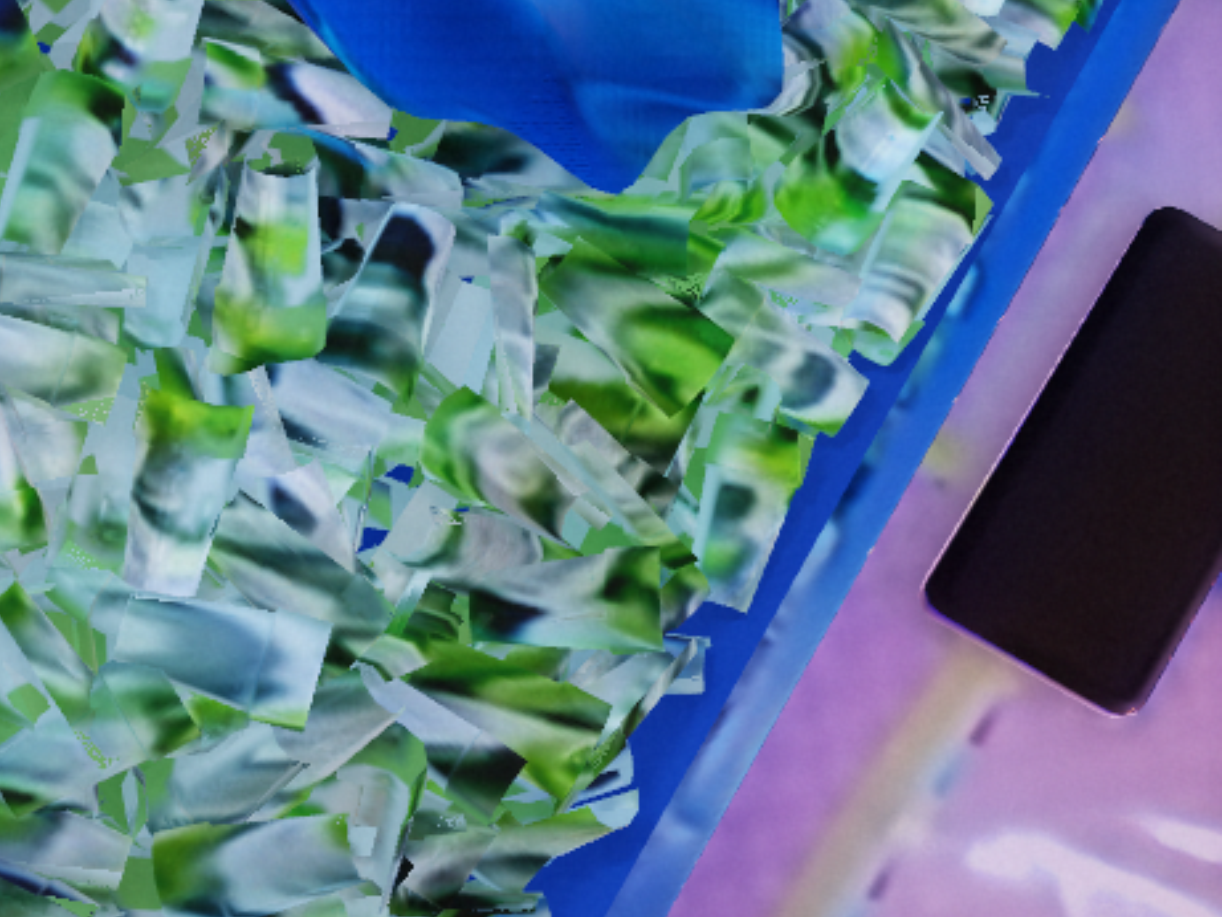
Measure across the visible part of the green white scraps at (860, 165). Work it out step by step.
Actual size ≈ 2.9 cm
Opposite edges: (823, 135), (895, 193)
Size in pixels = √((895 − 823)² + (193 − 135)²) = 92 px
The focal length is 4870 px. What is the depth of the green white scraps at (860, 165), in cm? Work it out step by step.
Depth = focal length × actual size ÷ size in pixels = 4870 × 2.9 ÷ 92 = 153.5 cm
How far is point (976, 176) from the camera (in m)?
1.571
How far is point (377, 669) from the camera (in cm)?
142.4
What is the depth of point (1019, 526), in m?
1.582
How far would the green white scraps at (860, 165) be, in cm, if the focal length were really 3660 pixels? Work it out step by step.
Depth = focal length × actual size ÷ size in pixels = 3660 × 2.9 ÷ 92 = 115.4 cm
